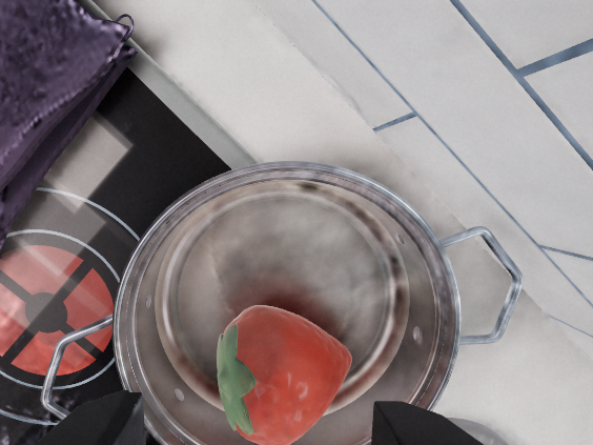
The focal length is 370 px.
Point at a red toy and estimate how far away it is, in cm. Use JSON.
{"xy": [291, 370], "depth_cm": 10.1}
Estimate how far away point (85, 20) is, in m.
0.11
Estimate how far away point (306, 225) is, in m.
0.13
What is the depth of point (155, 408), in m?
0.11
